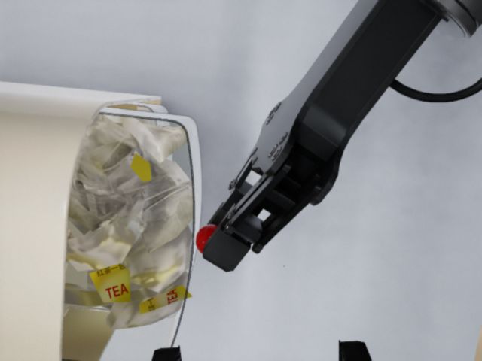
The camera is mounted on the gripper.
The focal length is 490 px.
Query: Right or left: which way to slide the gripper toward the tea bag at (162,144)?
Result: Left.
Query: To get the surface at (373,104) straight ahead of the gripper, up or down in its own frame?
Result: Up.
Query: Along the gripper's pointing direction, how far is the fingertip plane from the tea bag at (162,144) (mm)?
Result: About 83mm.
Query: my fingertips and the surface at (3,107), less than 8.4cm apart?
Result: No.
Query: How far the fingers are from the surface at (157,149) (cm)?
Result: About 10.6cm.
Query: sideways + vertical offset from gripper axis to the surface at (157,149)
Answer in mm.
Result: Left by 46mm, then up by 54mm.
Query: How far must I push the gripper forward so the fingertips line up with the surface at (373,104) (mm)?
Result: About 61mm.
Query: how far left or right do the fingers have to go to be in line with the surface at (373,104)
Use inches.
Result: Right by 1.9in.
